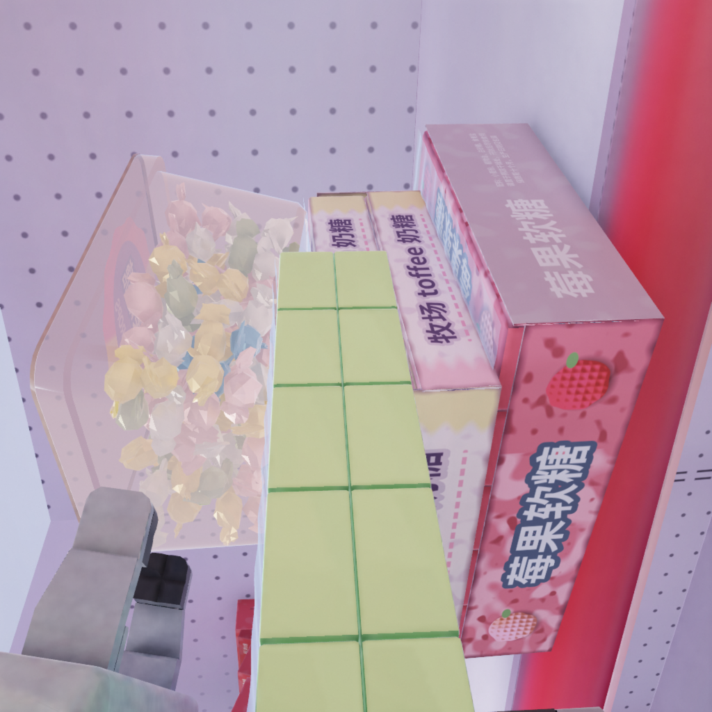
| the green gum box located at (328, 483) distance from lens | 9.5 centimeters |
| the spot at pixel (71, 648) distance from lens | 18.8 centimeters |
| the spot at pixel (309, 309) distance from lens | 12.9 centimeters |
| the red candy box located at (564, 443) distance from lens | 21.7 centimeters |
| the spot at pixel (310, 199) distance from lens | 27.8 centimeters |
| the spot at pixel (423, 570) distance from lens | 8.4 centimeters |
